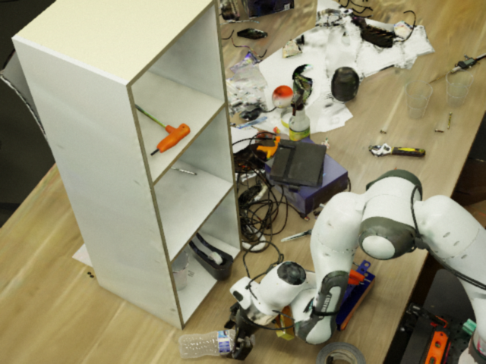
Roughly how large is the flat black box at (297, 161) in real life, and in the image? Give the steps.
Real span ≈ 14.9 cm
Endpoints: (274, 158), (322, 166)
Span in the image = √((322 − 274)² + (166 − 158)²) = 49 px
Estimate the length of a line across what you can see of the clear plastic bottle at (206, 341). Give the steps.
Real span ≈ 5.5 cm
Endpoints: (206, 333), (208, 354)
Span in the image = √((208 − 206)² + (354 − 333)²) = 21 px
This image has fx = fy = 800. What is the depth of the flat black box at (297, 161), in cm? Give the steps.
Distance = focal length × real span / span in the image = 800 × 14.9 / 49 = 243.3 cm
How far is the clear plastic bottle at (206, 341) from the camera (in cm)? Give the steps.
Distance = focal length × real span / span in the image = 800 × 5.5 / 21 = 209.5 cm
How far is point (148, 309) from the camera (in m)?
2.218
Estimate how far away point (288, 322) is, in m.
2.031
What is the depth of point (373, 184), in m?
1.736
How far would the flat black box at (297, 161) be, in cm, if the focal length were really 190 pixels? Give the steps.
Distance = focal length × real span / span in the image = 190 × 14.9 / 49 = 57.8 cm
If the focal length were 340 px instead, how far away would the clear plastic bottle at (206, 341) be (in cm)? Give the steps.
Distance = focal length × real span / span in the image = 340 × 5.5 / 21 = 89.0 cm
